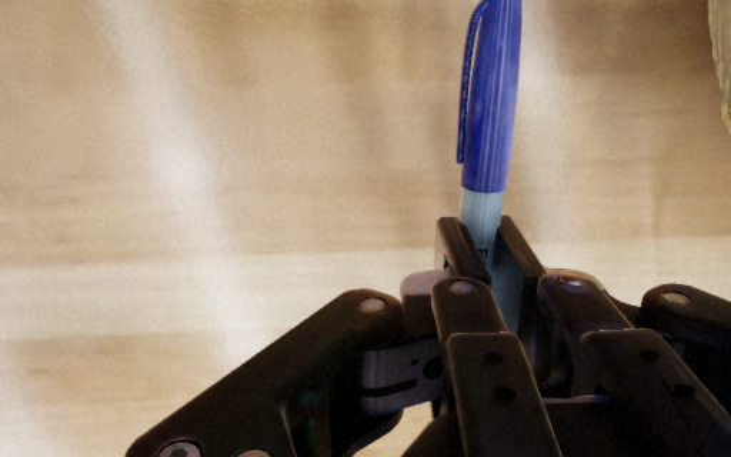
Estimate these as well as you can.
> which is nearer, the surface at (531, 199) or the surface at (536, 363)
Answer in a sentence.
I'd say the surface at (536, 363).
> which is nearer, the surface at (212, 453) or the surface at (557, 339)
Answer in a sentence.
I'd say the surface at (212, 453).
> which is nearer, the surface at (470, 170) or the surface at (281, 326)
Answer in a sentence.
I'd say the surface at (470, 170).
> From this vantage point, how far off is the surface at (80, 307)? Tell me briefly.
Close to 204 mm.
